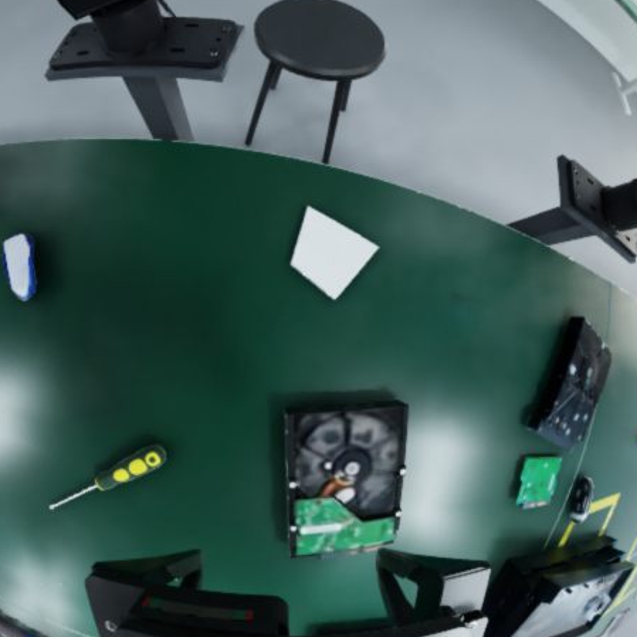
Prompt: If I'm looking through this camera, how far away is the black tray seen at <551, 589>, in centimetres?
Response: 23.7 centimetres.

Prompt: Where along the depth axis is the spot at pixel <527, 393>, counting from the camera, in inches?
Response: 12.6 inches.

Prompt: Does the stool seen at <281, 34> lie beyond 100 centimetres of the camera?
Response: No.

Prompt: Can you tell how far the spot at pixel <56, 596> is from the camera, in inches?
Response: 8.2 inches.

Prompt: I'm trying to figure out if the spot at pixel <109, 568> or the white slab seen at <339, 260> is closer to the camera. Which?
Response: The spot at pixel <109, 568>.

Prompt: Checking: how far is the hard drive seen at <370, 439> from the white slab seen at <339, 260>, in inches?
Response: 5.8 inches.

